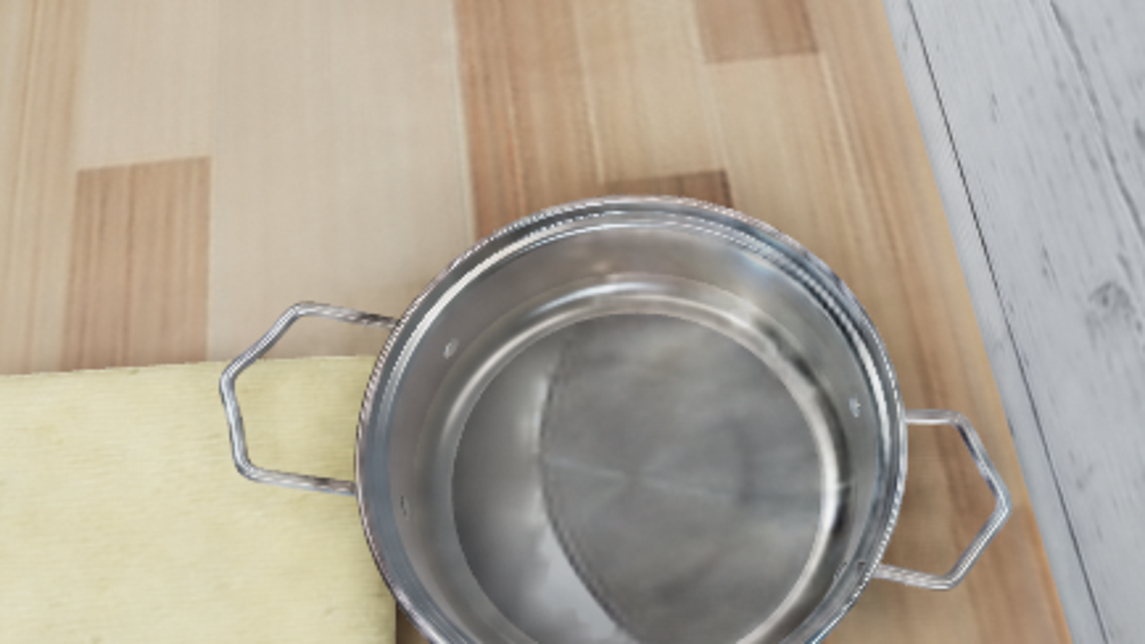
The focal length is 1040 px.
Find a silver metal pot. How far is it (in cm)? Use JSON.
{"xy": [668, 384], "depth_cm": 22.0}
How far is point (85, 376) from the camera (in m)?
0.213
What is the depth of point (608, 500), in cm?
21.0
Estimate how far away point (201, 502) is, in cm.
20.2
